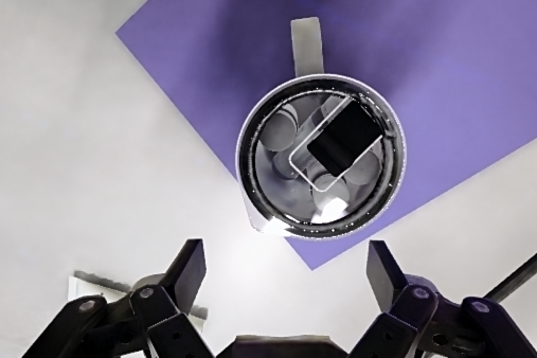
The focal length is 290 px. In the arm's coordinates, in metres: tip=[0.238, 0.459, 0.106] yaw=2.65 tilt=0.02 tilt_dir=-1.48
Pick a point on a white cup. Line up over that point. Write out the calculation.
White cup: at (301, 43)
Spot straight below the gripper: (288, 185)
Error right in the image ≈ 0.008 m
Error up in the image ≈ 0.103 m
Image right, in the arm's axes = (cos(yaw), sin(yaw)) = (cos(2.65), sin(2.65)) = (-0.882, 0.472)
Image up, in the arm's axes = (-sin(yaw), cos(yaw)) = (-0.472, -0.882)
Move = error right * image right + error up * image up = 0.008 * (-0.882, 0.472) + 0.103 * (-0.472, -0.882) = (-0.056, -0.087) m
Goal = tip + move = (0.238, 0.459) + (-0.056, -0.087) = (0.182, 0.372) m
Distance to move = sqrt((-0.056)^2 + (-0.087)^2) = 0.103 m
Lined up to begin with (within 0.02 m)? 0.103 >= 0.02, so no
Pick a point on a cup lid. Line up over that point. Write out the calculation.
Cup lid: at (305, 141)
Spot straight below the gripper: (288, 185)
Error right in the image ≈ 0.010 m
Error up in the image ≈ 0.057 m
Image right, in the arm's axes = (cos(yaw), sin(yaw)) = (cos(2.65), sin(2.65)) = (-0.882, 0.472)
Image up, in the arm's axes = (-sin(yaw), cos(yaw)) = (-0.472, -0.882)
Move = error right * image right + error up * image up = 0.010 * (-0.882, 0.472) + 0.057 * (-0.472, -0.882) = (-0.036, -0.046) m
Goal = tip + move = (0.238, 0.459) + (-0.036, -0.046) = (0.202, 0.413) m
Distance to move = sqrt((-0.036)^2 + (-0.046)^2) = 0.058 m
Lined up to begin with (within 0.02 m)? 0.058 >= 0.02, so no
